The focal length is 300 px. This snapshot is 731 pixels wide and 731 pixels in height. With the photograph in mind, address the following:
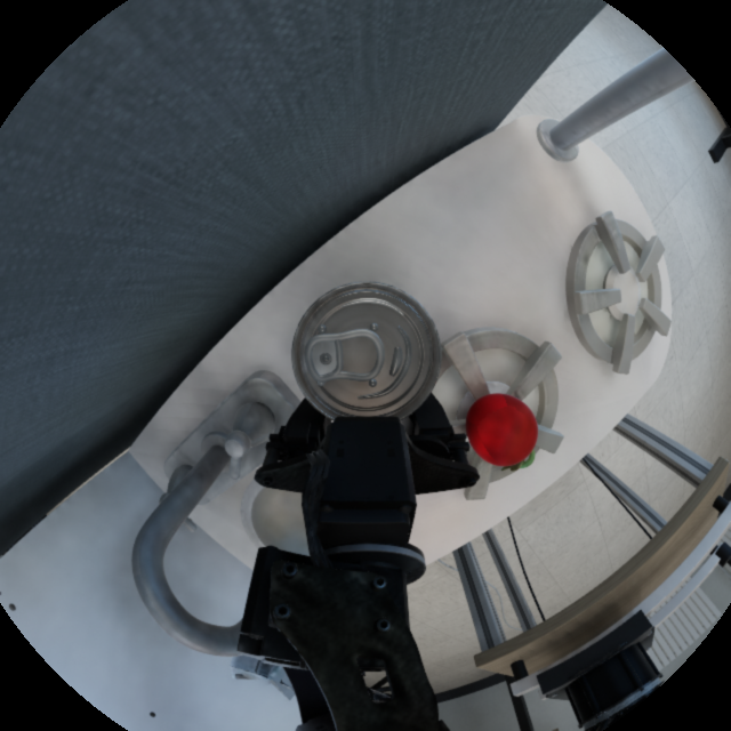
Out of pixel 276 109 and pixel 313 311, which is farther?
pixel 313 311

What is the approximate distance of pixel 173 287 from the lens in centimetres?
12.2

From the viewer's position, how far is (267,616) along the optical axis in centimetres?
5.5

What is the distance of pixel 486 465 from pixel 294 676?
19.2cm

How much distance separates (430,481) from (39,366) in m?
0.173

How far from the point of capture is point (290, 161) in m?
0.097

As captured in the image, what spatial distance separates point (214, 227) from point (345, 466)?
106 mm

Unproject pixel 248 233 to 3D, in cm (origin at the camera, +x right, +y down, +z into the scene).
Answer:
(-5.9, -6.7, 13.4)

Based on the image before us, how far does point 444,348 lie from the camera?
18.9cm

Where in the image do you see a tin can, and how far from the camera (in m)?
(361, 345), 0.137 m

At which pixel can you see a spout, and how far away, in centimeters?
(182,620), 8.6 centimeters

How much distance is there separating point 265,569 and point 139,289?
0.376 feet

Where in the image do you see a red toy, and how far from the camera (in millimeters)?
(504,441), 165 millimeters

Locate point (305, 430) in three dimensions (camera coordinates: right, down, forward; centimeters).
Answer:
(-2.8, 3.1, 13.9)

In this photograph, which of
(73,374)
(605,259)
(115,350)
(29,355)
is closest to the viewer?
(29,355)

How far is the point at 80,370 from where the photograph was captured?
10.0cm

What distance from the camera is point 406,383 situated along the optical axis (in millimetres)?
141

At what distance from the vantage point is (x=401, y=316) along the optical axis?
134 mm

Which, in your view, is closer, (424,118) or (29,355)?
(29,355)

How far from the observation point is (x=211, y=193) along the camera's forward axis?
0.271 feet
